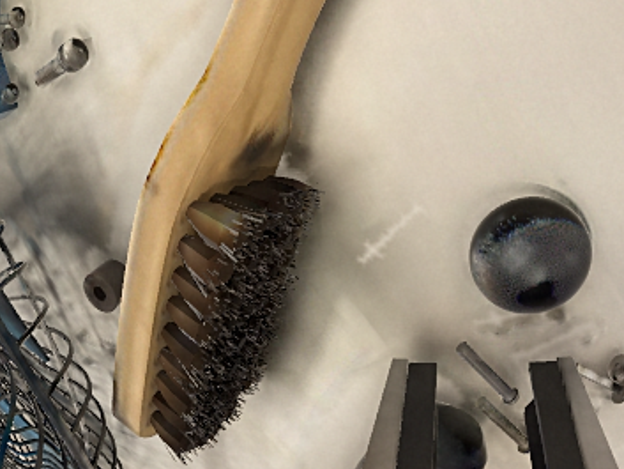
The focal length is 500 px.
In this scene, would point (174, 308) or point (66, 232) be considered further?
point (66, 232)

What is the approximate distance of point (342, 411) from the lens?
0.165m

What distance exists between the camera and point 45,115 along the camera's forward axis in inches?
5.88

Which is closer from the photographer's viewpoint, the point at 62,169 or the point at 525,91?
the point at 525,91

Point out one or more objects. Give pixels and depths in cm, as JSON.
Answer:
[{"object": "wooden brush", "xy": [200, 229], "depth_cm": 10.1}, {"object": "black dome cap", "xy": [543, 264], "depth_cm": 11.1}]

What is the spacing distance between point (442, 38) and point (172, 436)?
124 mm

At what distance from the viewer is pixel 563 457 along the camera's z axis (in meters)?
0.090

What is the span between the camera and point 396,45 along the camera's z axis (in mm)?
113

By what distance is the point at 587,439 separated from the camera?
91 millimetres

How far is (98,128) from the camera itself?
0.145m

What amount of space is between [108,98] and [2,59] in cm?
5.0

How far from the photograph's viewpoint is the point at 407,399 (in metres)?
0.117

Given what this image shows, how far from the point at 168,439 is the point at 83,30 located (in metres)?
0.116

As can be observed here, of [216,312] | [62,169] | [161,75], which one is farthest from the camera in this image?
[62,169]

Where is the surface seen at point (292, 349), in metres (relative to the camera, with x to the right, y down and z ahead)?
(-0.007, 0.036, 0.158)

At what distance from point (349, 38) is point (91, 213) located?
0.332 ft

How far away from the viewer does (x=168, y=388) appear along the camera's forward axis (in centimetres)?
12.4

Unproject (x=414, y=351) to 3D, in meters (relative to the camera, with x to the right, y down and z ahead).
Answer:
(0.030, 0.035, 0.147)
